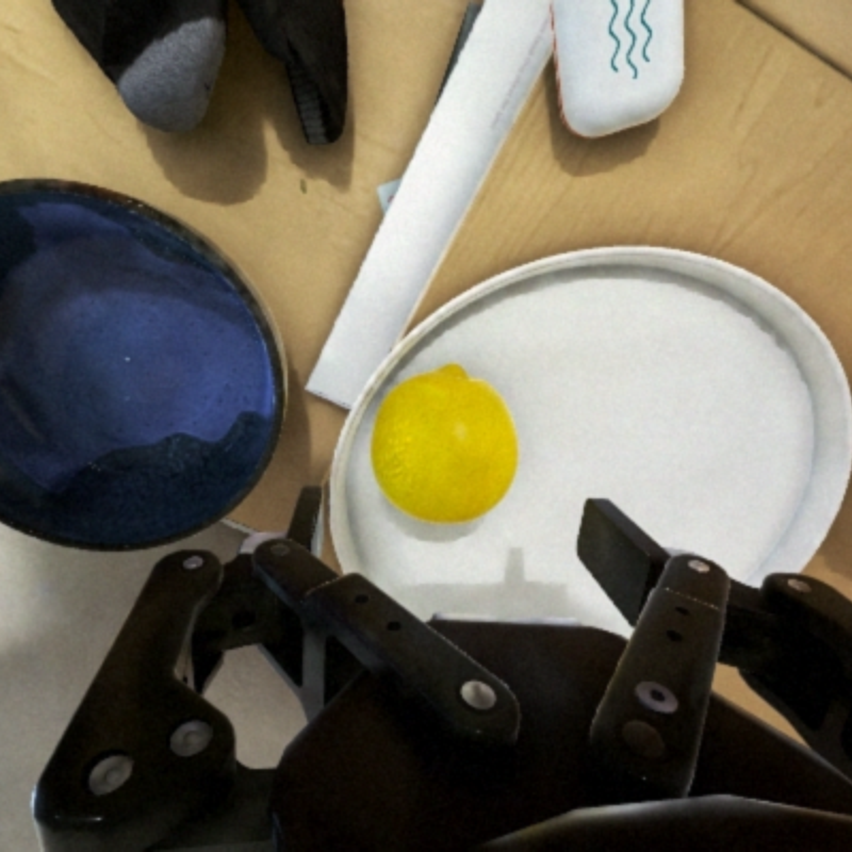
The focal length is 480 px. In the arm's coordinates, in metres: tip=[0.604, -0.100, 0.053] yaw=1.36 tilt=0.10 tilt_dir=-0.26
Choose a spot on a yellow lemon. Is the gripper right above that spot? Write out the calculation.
Yellow lemon: pixel (427, 427)
Spot straight below the gripper: (437, 472)
Error right in the picture ≈ -0.005 m
Error up in the picture ≈ 0.015 m
Picture right, in the arm's axes = (cos(yaw), sin(yaw)) = (cos(1.36), sin(1.36)) = (0.209, 0.978)
Picture up, in the arm's axes = (-sin(yaw), cos(yaw)) = (-0.978, 0.209)
Move = error right × picture right + error up × picture up = -0.005 × (0.209, 0.978) + 0.015 × (-0.978, 0.209) = (-0.016, -0.002) m
New position = tip + move = (0.604, -0.100) + (-0.016, -0.002) = (0.588, -0.102) m
Distance to move = √((-0.016)² + (-0.002)²) = 0.016 m
Lined up (within 0.02 m)? 0.016 < 0.02, so yes
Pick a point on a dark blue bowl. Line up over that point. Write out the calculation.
Dark blue bowl: pixel (139, 322)
Spot straight below the gripper: (437, 472)
Error right in the picture ≈ -0.160 m
Error up in the picture ≈ 0.033 m
Picture right, in the arm's axes = (cos(yaw), sin(yaw)) = (cos(1.36), sin(1.36)) = (0.209, 0.978)
Picture up, in the arm's axes = (-sin(yaw), cos(yaw)) = (-0.978, 0.209)
Move = error right × picture right + error up × picture up = -0.160 × (0.209, 0.978) + 0.033 × (-0.978, 0.209) = (-0.066, -0.150) m
New position = tip + move = (0.604, -0.100) + (-0.066, -0.150) = (0.538, -0.250) m
Distance to move = √((-0.066)² + (-0.150)²) = 0.164 m
Lined up already (within 0.02 m)? 0.164 ≥ 0.02, so no
